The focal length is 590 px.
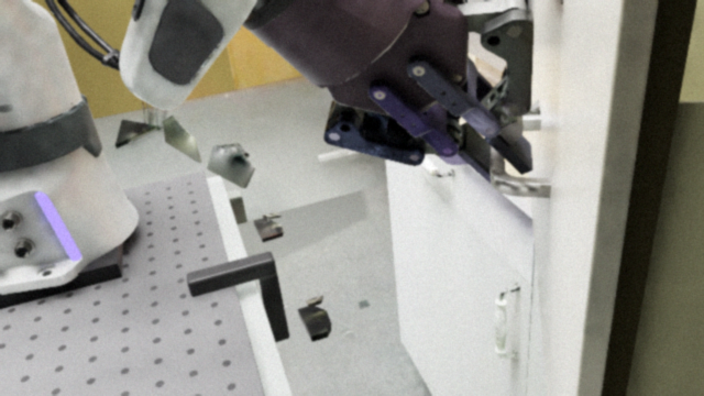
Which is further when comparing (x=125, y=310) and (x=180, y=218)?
(x=180, y=218)

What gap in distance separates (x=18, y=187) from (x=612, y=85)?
1.717 ft

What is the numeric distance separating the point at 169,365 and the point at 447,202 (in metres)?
0.681

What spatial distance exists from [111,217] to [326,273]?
1.558 m

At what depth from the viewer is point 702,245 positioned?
172 mm

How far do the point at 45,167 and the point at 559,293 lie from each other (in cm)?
46.3

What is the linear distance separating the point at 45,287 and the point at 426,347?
39.84 inches

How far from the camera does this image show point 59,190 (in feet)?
1.760

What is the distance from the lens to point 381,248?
2.222 metres

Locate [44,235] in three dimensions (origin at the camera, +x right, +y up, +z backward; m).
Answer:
(-0.285, -0.035, -0.544)

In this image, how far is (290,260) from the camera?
2.213 meters

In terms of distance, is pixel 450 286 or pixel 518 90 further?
pixel 450 286

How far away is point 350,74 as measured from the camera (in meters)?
0.261

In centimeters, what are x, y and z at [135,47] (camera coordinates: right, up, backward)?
(-8.2, 5.7, -22.3)

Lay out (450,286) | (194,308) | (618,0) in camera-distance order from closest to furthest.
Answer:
(618,0) → (194,308) → (450,286)

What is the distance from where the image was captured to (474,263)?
99.7 centimetres

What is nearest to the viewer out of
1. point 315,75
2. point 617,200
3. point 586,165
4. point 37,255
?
point 617,200

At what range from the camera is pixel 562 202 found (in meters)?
0.247

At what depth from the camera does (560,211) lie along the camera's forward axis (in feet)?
0.836

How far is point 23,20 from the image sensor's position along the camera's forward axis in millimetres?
486

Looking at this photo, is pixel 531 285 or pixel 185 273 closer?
pixel 185 273

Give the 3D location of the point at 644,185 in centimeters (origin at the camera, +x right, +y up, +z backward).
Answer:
(7.8, 0.3, -15.8)

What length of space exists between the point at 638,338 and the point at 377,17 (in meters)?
0.156
